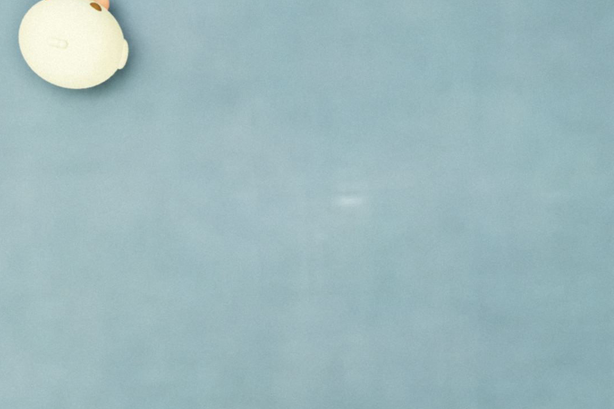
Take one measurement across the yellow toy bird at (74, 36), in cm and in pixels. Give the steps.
Real size ≈ 3.2 cm
Opposite edges: (23, 58), (115, 19)
Size in pixels = √((115 - 23)² + (58 - 19)²) = 100 px
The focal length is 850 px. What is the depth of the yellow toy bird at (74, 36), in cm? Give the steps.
Depth = focal length × real size / size in pixels = 850 × 3.2 / 100 = 27.2 cm
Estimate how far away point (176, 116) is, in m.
0.306
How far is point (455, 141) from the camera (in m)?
0.306
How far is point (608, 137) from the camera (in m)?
0.305
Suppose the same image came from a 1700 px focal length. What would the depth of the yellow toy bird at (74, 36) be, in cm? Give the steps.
Depth = focal length × real size / size in pixels = 1700 × 3.2 / 100 = 54.4 cm
